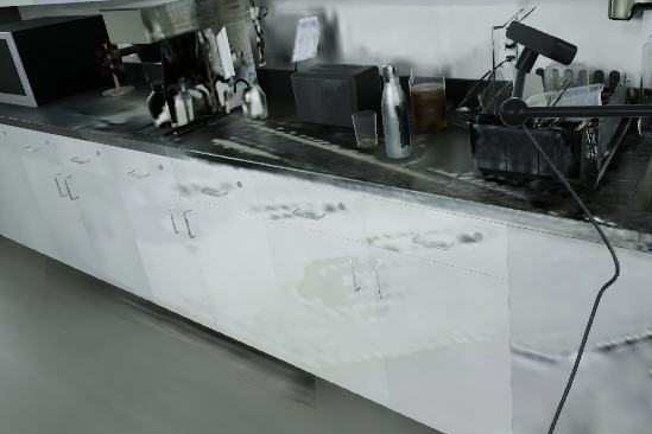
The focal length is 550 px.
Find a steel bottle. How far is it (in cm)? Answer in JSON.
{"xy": [397, 128], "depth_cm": 148.0}
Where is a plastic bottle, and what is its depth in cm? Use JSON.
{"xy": [650, 68], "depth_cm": 139.4}
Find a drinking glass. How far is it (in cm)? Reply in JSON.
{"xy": [365, 136], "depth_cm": 160.4}
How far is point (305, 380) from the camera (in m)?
1.954
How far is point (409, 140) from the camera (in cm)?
151.2
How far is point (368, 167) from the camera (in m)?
1.479
